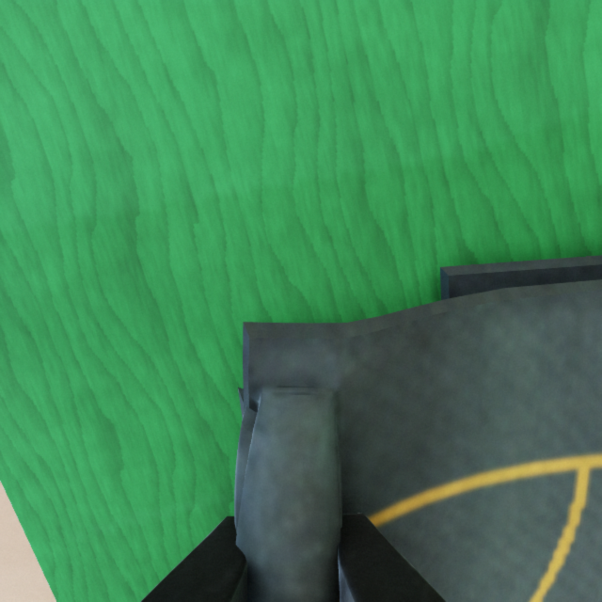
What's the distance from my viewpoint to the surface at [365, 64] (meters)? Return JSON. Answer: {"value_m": 0.106}
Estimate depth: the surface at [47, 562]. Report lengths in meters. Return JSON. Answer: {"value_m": 0.143}
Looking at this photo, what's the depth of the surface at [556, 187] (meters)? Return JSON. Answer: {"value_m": 0.109}
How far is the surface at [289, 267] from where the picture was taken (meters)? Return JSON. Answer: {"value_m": 0.117}
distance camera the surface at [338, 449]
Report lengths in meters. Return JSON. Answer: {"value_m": 0.082}
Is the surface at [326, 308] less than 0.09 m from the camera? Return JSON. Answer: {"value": false}
